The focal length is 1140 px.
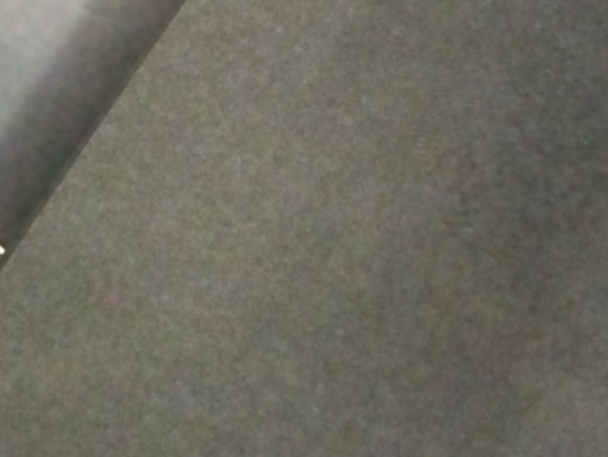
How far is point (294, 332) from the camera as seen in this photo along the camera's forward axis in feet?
1.563

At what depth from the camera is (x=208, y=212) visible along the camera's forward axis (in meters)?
0.483

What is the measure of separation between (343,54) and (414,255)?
8.8 centimetres

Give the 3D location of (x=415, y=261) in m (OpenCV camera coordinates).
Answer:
(0.045, 0.013, 0.467)

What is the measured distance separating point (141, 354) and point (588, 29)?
0.228 metres

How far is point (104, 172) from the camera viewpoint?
1.611ft

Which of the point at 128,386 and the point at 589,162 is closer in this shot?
the point at 589,162

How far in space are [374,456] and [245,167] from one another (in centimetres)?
12.8

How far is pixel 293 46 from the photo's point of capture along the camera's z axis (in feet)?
1.560

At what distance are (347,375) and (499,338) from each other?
0.208 ft

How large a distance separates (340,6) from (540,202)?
0.115m

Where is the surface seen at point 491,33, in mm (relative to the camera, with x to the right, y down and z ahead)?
(77, -79, 460)

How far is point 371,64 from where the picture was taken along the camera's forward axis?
46.9cm

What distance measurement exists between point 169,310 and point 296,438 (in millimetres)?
74

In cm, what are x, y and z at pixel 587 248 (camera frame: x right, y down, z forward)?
(11.2, 0.8, 45.4)

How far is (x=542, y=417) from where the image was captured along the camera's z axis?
45.9 cm

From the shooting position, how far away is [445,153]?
464 mm

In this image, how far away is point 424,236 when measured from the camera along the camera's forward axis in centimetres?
46.6

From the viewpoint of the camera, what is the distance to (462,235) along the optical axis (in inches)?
18.24
